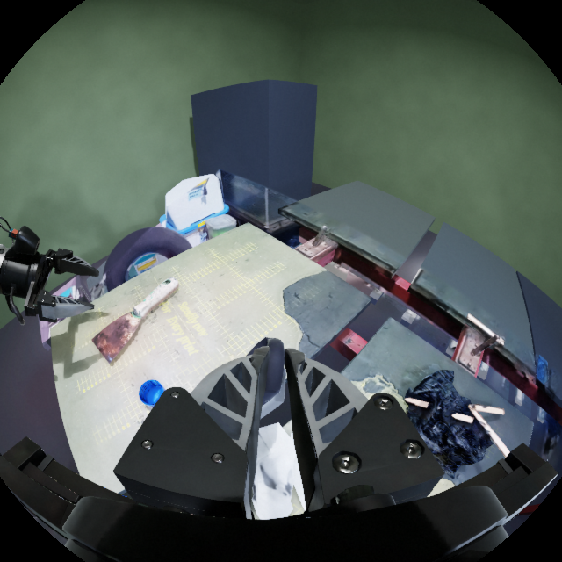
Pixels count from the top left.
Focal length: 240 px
Q: What's the distance to point (172, 241) from the camera position?
1: 5.38 metres 2: 2.13 metres 3: 1.34 metres 4: 3.38 metres
A: 3: 1.34 metres
Q: Estimate the distance that separates the rusty putty knife at (107, 342) and point (267, 398).
1: 0.12 metres 2: 0.22 metres 3: 0.71 metres 4: 0.39 metres
A: 4: 0.39 metres
Q: Depth estimate for the long wooden stick at (474, 412), please.
1: 0.21 metres 2: 0.11 metres 3: 0.40 metres 4: 0.77 metres
A: 1: 0.21 metres
Q: Going by depth from the camera, is the rusty putty knife at (107, 342) the nearer one relative to point (139, 245)?
1: No 2: Yes
A: 2: Yes
Q: Based on this photo, what's the distance between the long wooden stick at (474, 412) and point (139, 245)?
1: 2.93 metres 2: 1.64 metres 3: 0.92 metres
A: 2: 1.64 metres
Q: Is point (205, 217) in excess of 1 metre from the lens?
1: Yes 2: No
A: 1: Yes
Q: the camera and point (198, 187) more than 2.5 metres apart?
1: No 2: Yes
A: 1: No
Q: If I'm looking through this camera, how far away is point (115, 259)?
1: 0.69 metres 2: 1.20 metres
A: 2: 1.20 metres
